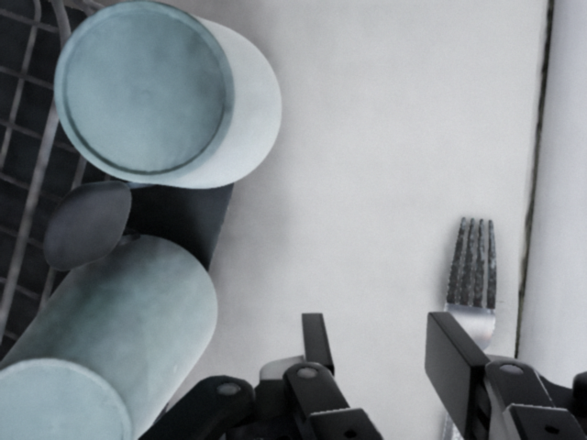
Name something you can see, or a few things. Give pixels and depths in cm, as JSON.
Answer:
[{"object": "light blue cup", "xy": [149, 111], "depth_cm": 16.1}, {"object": "silver fork", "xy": [481, 323], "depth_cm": 27.2}, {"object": "dish rack", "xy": [105, 203], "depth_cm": 22.2}]

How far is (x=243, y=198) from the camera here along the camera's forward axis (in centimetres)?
32.3

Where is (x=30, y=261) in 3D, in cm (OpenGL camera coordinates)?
(-17.4, -2.8, -34.2)

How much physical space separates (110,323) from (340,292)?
0.485ft

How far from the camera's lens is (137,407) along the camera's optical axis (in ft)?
0.602

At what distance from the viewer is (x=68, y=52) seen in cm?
15.5

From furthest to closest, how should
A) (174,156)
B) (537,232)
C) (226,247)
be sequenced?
(226,247)
(537,232)
(174,156)

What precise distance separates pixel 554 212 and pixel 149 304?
0.665 ft

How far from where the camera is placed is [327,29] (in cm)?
30.3

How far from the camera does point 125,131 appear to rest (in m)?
0.162

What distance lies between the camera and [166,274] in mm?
258

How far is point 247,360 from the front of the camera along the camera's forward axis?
32.9cm

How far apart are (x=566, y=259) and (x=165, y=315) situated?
19.7 cm

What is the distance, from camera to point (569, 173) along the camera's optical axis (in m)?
0.257

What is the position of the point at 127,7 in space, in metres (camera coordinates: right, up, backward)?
(-0.049, 0.063, -0.154)

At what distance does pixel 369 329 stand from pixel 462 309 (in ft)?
0.192

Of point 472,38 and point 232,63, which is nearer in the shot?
point 232,63

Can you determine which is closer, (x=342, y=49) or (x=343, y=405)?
(x=343, y=405)
